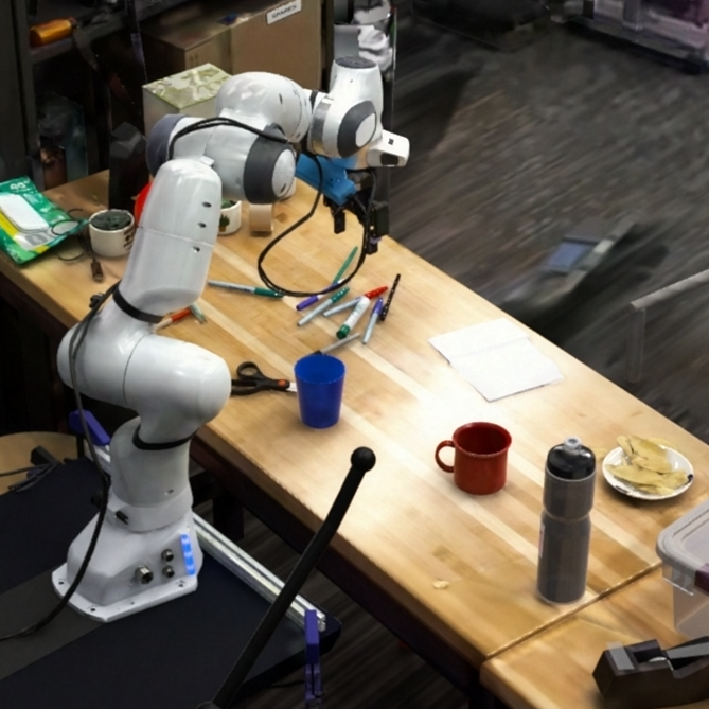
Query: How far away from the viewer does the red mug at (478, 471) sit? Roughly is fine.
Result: Approx. 3.1m.
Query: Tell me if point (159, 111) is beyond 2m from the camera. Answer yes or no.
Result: Yes.
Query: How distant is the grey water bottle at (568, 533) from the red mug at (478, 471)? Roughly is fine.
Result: Approx. 0.3m.
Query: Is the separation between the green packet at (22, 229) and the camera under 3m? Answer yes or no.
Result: No.
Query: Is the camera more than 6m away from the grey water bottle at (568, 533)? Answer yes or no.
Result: No.
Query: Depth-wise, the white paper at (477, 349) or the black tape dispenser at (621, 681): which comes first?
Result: The black tape dispenser.
